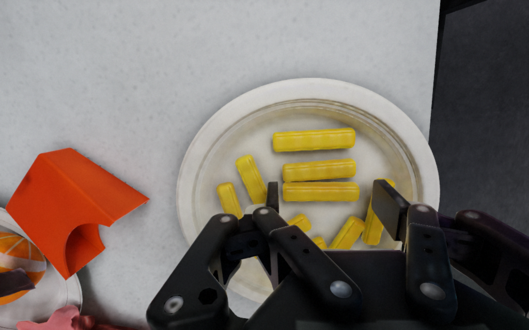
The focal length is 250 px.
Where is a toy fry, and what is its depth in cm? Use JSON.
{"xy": [316, 168], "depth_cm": 16.8}
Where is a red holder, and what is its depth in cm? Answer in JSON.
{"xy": [48, 192], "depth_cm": 16.6}
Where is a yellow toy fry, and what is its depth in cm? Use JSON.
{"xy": [257, 185], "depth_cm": 17.5}
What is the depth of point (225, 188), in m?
0.177
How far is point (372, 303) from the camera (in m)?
0.075
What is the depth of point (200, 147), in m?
0.159
